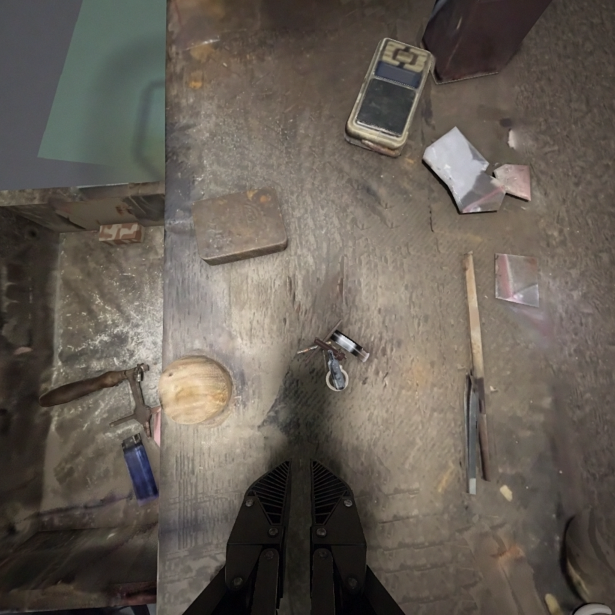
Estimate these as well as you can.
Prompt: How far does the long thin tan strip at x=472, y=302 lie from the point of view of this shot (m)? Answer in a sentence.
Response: The range from the camera to the long thin tan strip at x=472, y=302 is 0.230 m.

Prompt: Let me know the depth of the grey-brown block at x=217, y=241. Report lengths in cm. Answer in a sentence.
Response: From where the picture was taken, the grey-brown block at x=217, y=241 is about 22.1 cm away.

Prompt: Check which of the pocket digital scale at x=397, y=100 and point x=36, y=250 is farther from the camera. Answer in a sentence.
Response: Of the pocket digital scale at x=397, y=100 and point x=36, y=250, the more remote from the camera is point x=36, y=250.

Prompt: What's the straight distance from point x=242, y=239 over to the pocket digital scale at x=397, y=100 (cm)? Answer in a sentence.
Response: Going straight from point x=242, y=239 to the pocket digital scale at x=397, y=100 covers 21.7 cm.

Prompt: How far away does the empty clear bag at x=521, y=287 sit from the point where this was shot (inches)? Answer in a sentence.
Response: From where the picture was taken, the empty clear bag at x=521, y=287 is about 9.2 in away.

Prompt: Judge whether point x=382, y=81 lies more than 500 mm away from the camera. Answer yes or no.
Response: No

